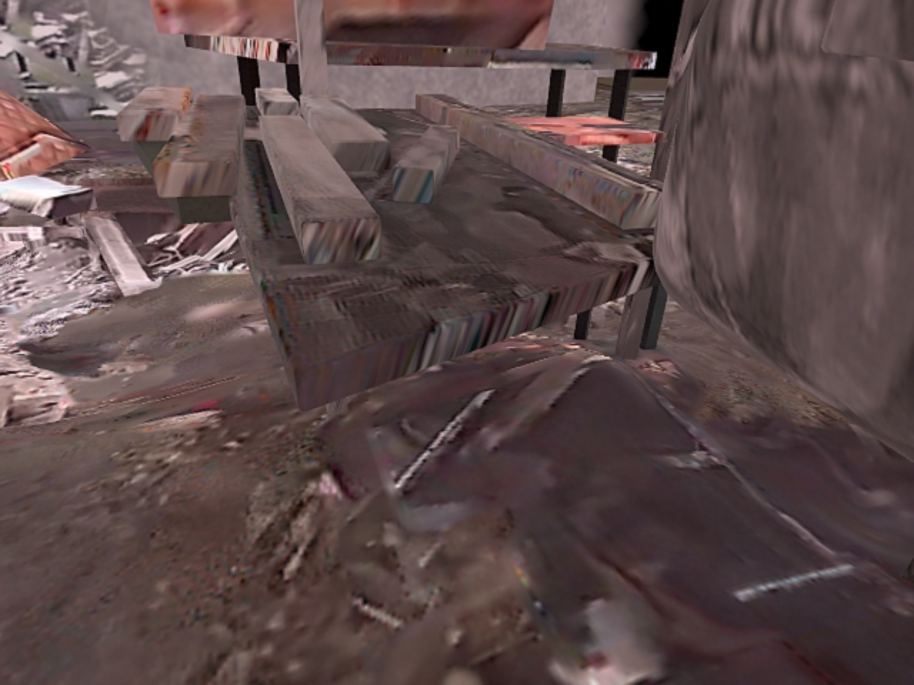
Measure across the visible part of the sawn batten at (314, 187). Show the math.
Real size ≈ 4.7 cm
Opposite edges: (283, 199), (348, 176)
Size in the image = √((348 - 283)² + (199 - 176)²) = 69 px
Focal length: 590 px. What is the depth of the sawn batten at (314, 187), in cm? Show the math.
Distance = focal length × real size / size in the image = 590 × 4.7 / 69 = 40.2 cm
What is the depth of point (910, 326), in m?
0.17
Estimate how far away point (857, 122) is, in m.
0.17
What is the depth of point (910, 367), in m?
0.17
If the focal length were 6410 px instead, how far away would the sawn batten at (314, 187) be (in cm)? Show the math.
Distance = focal length × real size / size in the image = 6410 × 4.7 / 69 = 436.6 cm
